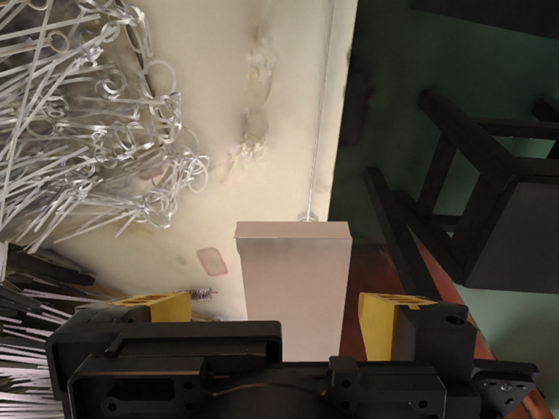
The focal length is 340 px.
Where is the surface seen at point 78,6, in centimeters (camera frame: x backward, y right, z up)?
(-18.8, -11.3, 11.4)

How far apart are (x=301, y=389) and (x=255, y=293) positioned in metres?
0.08

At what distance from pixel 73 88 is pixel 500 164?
0.67 m

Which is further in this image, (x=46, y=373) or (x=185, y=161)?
(x=46, y=373)

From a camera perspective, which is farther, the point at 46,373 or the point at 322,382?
the point at 46,373

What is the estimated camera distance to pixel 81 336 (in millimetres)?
100

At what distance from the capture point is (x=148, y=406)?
8.7 cm

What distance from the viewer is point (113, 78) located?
0.22 metres

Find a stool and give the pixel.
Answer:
[507, 242]

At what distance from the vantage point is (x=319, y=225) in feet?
0.50

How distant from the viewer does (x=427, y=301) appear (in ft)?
0.45

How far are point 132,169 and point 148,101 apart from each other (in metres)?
0.07

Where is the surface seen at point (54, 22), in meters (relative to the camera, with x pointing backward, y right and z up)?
(-0.197, -0.132, 0.110)

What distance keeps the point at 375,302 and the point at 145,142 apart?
200 millimetres

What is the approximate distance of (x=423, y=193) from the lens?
89.1cm

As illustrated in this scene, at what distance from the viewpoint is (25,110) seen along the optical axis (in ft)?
0.70

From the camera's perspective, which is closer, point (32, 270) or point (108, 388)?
point (108, 388)

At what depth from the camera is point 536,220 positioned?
61.6cm
